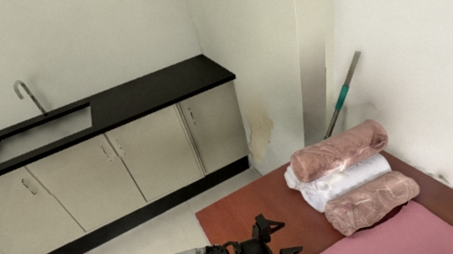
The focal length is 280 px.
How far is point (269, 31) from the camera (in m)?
1.195
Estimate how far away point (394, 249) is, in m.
0.800
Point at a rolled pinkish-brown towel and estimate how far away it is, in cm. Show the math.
Pixel: (372, 135)
Edge pixels: (293, 172), (386, 131)
Span in the image = √((386 - 293)² + (172 - 131)²) = 102 px
Actual span ≈ 34.0 cm
Distance = focal length · actual span / span in the image = 280 · 34.0 / 102 = 93.3 cm
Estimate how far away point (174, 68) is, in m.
2.098
